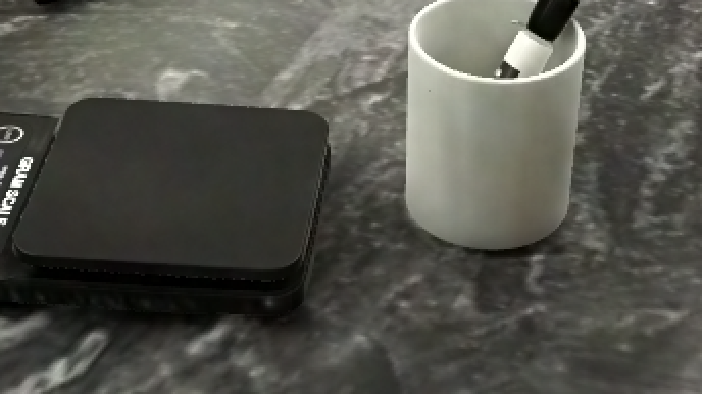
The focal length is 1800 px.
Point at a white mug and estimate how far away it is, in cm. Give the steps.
Location: (490, 194)
Edge pixels: (406, 118), (577, 122)
Apparent span = √((577 − 406)² + (122 − 118)²) = 171 px
True span ≈ 8.0 cm
Depth = focal length × true span / apparent span = 1800 × 8.0 / 171 = 84.2 cm
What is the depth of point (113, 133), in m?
0.860
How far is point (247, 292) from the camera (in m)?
0.791
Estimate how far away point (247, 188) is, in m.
0.832
